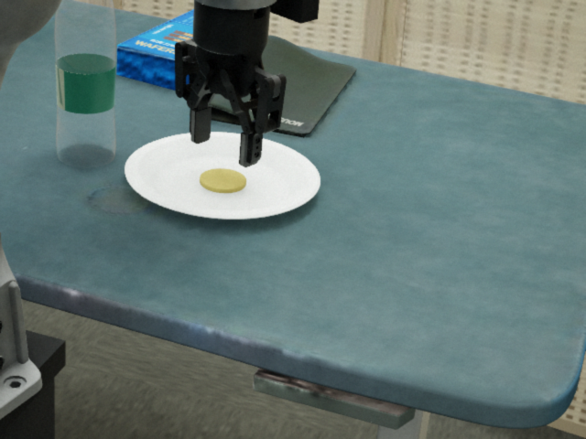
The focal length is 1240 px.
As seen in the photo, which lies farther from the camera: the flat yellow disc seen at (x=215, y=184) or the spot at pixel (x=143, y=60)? spot at pixel (x=143, y=60)
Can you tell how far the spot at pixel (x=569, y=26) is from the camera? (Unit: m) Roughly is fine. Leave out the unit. 1.8
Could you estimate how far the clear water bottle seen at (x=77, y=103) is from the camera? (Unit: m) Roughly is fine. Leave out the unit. 1.3
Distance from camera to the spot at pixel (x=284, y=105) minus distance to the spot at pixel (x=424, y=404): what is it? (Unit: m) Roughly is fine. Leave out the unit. 0.5
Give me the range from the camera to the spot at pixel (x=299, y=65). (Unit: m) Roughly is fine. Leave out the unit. 1.6
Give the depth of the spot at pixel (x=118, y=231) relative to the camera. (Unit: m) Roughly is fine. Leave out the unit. 1.2
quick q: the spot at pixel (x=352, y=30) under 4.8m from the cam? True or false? true
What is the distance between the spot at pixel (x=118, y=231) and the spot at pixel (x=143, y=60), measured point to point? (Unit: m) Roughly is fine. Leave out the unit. 0.4
